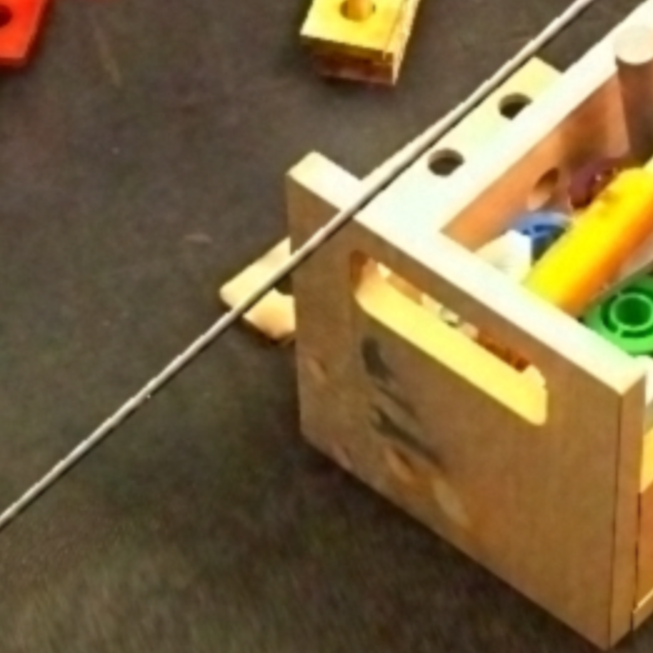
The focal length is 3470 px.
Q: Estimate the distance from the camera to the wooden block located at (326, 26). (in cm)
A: 119.8cm
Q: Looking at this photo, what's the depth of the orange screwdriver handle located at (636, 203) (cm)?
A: 107.2cm
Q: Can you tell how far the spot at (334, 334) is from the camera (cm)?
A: 105.3cm
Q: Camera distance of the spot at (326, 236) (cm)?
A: 61.9cm
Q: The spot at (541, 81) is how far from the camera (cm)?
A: 119.9cm
